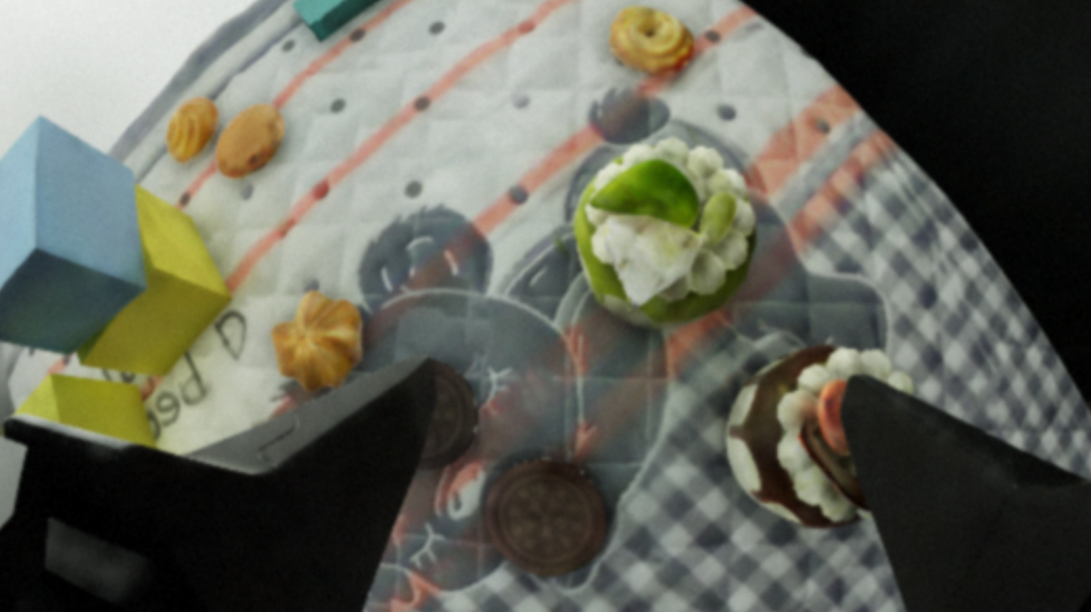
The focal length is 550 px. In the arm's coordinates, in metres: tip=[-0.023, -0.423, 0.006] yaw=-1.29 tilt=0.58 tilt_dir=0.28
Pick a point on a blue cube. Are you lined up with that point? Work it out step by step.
Blue cube: pixel (53, 184)
Going straight down, the gripper lands at: (623, 404)
Error right in the image ≈ -0.203 m
Error up in the image ≈ 0.054 m
Image right, in the arm's axes = (cos(yaw), sin(yaw)) = (cos(-1.29), sin(-1.29)) = (0.277, -0.961)
Image up, in the arm's axes = (-sin(yaw), cos(yaw)) = (0.961, 0.277)
Move = error right * image right + error up * image up = -0.203 * (0.277, -0.961) + 0.054 * (0.961, 0.277) = (-0.004, 0.210) m
New position = tip + move = (-0.023, -0.423) + (-0.004, 0.210) = (-0.027, -0.213) m
Distance to move = sqrt((-0.004)^2 + 0.210^2) = 0.210 m
Lined up (within 0.02 m)? 0.210 >= 0.02, so no
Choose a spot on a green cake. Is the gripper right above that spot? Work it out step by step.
Green cake: pixel (663, 251)
Going straight down, the gripper lands at: (623, 404)
Error right in the image ≈ 0.009 m
Error up in the image ≈ 0.045 m
Image right, in the arm's axes = (cos(yaw), sin(yaw)) = (cos(-1.29), sin(-1.29)) = (0.277, -0.961)
Image up, in the arm's axes = (-sin(yaw), cos(yaw)) = (0.961, 0.277)
Move = error right * image right + error up * image up = 0.009 * (0.277, -0.961) + 0.045 * (0.961, 0.277) = (0.046, 0.004) m
New position = tip + move = (-0.023, -0.423) + (0.046, 0.004) = (0.023, -0.419) m
Distance to move = sqrt(0.046^2 + 0.004^2) = 0.046 m
Lined up (within 0.02 m)? 0.046 >= 0.02, so no
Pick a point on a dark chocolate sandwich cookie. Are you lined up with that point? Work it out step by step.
Dark chocolate sandwich cookie: pixel (531, 508)
Going straight down, the gripper lands at: (623, 404)
Error right in the image ≈ -0.033 m
Error up in the image ≈ -0.042 m
Image right, in the arm's axes = (cos(yaw), sin(yaw)) = (cos(-1.29), sin(-1.29)) = (0.277, -0.961)
Image up, in the arm's axes = (-sin(yaw), cos(yaw)) = (0.961, 0.277)
Move = error right * image right + error up * image up = -0.033 * (0.277, -0.961) + (-0.042) * (0.961, 0.277) = (-0.050, 0.020) m
New position = tip + move = (-0.023, -0.423) + (-0.050, 0.020) = (-0.073, -0.403) m
Distance to move = sqrt((-0.050)^2 + 0.020^2) = 0.054 m
Lined up (within 0.02 m)? 0.054 >= 0.02, so no
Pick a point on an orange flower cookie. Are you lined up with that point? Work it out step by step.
Orange flower cookie: pixel (333, 333)
Going straight down, the gripper lands at: (623, 404)
Error right in the image ≈ -0.121 m
Error up in the image ≈ 0.021 m
Image right, in the arm's axes = (cos(yaw), sin(yaw)) = (cos(-1.29), sin(-1.29)) = (0.277, -0.961)
Image up, in the arm's axes = (-sin(yaw), cos(yaw)) = (0.961, 0.277)
Move = error right * image right + error up * image up = -0.121 * (0.277, -0.961) + 0.021 * (0.961, 0.277) = (-0.013, 0.122) m
New position = tip + move = (-0.023, -0.423) + (-0.013, 0.122) = (-0.036, -0.301) m
Distance to move = sqrt((-0.013)^2 + 0.122^2) = 0.123 m
Lined up (within 0.02 m)? 0.123 >= 0.02, so no
